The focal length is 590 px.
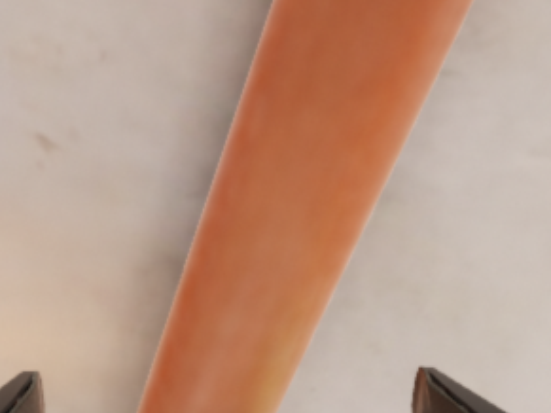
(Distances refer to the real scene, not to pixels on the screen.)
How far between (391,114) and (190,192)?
9.9cm

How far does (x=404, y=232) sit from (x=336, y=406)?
0.106 meters

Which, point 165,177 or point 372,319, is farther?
point 372,319

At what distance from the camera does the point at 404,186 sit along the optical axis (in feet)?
0.836

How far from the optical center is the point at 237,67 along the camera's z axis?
221 millimetres

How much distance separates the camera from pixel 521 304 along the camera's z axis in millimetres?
292

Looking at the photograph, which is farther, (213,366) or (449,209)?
(449,209)

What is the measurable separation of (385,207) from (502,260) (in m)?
0.062

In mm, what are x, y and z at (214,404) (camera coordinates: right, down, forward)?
(-23, 74, 226)

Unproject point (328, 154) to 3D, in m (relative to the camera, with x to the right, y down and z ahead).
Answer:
(0.015, -0.016, 0.179)

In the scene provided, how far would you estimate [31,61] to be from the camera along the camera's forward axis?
211mm

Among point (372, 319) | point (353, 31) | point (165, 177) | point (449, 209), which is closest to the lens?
point (353, 31)

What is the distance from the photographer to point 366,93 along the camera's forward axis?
0.560 ft

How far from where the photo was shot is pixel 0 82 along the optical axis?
0.213 m

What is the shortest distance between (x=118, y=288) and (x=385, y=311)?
0.408 ft

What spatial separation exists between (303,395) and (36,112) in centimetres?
19.1

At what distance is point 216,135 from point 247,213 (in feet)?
0.173

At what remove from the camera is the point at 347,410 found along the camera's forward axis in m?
0.316

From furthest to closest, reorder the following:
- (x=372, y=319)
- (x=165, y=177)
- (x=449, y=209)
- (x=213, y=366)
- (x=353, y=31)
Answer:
(x=372, y=319) > (x=449, y=209) > (x=165, y=177) > (x=213, y=366) > (x=353, y=31)

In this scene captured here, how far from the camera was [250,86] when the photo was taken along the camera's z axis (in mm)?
188

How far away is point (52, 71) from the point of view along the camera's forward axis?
0.213 meters

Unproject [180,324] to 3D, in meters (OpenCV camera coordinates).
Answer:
(-0.036, 0.045, 0.224)
